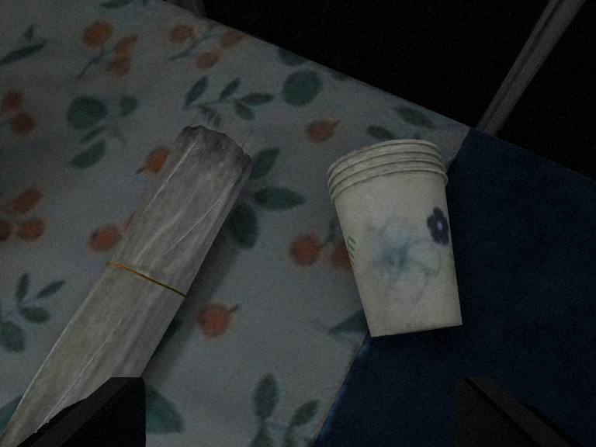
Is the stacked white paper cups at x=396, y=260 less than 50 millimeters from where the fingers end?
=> No.
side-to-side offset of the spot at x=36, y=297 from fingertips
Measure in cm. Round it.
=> 18 centimeters to the left.
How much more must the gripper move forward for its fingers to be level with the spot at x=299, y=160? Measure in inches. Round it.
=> 9 inches.
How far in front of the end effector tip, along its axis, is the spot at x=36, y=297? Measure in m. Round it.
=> 0.18 meters.
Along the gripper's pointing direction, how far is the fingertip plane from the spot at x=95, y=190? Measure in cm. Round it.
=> 22 centimeters.
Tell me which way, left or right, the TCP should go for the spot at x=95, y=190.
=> Left.
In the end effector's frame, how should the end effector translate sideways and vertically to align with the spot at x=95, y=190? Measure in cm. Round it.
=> 15 centimeters to the left and 7 centimeters up.
